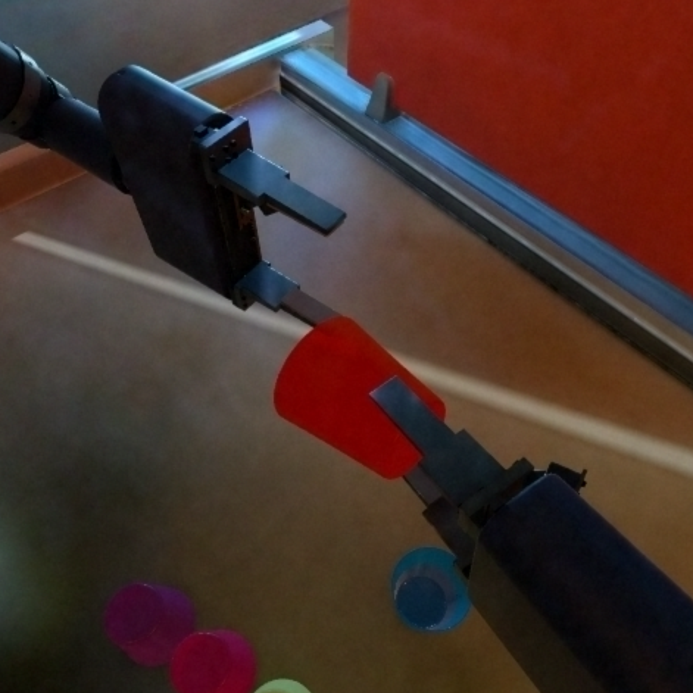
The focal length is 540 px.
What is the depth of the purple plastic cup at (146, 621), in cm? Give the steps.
True size ≈ 7.7 cm
Endpoints: (123, 650), (173, 588)
Size in the image = √((173 − 123)² + (650 − 588)²) = 80 px
Depth = focal length × true size ÷ size in the image = 540 × 7.7 ÷ 80 = 52.0 cm
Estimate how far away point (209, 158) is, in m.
0.32
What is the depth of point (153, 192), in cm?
38.6
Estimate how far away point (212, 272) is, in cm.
42.2
